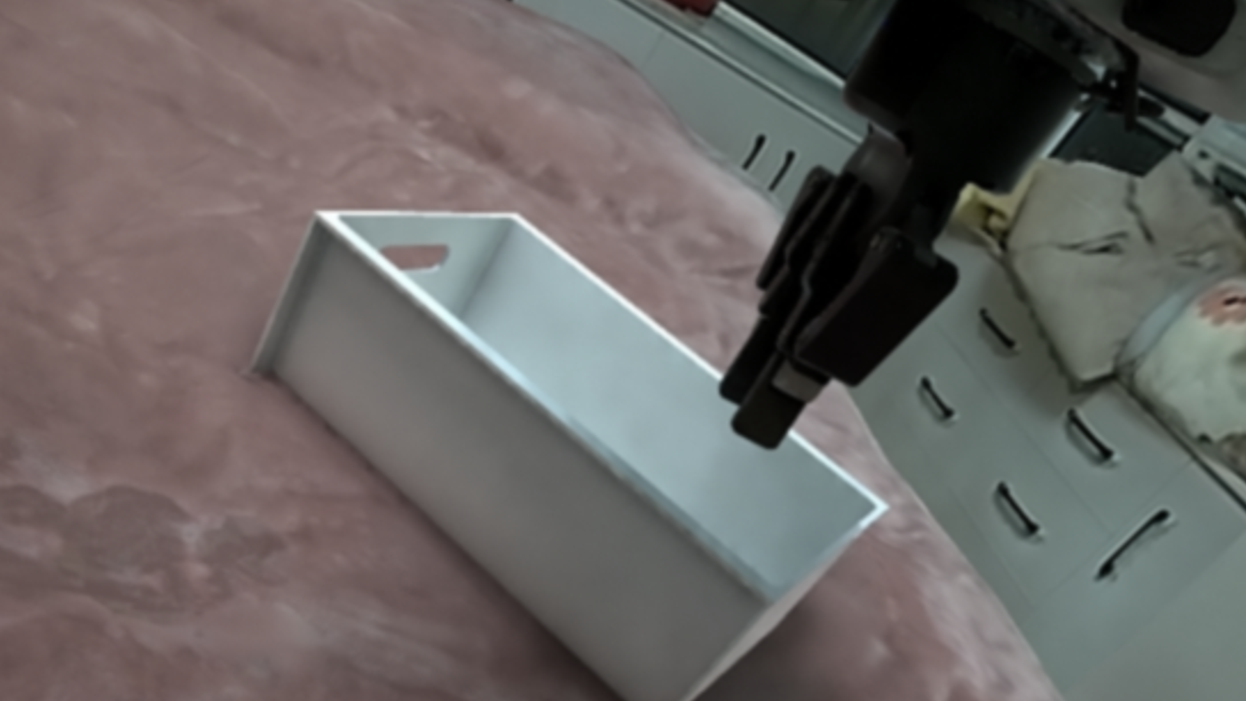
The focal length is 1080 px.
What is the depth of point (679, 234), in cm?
108.6
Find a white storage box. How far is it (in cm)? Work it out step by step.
Pixel: (663, 546)
Endpoints: (313, 213), (778, 623)
Size in the image = √((778 - 313)² + (623 - 213)²) = 620 px
True size ≈ 29.4 cm
Depth = focal length · true size / size in the image = 1080 · 29.4 / 620 = 51.2 cm
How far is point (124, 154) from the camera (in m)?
0.68
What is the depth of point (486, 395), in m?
0.51
